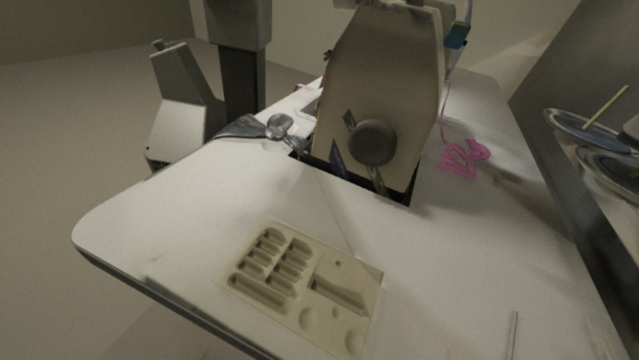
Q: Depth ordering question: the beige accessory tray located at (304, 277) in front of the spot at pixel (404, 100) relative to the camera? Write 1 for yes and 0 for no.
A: 1
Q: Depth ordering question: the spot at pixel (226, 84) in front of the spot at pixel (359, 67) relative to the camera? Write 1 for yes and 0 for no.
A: 0
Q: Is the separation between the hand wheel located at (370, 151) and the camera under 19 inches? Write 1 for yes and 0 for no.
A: 1
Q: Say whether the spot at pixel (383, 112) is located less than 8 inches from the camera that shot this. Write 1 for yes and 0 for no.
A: 0
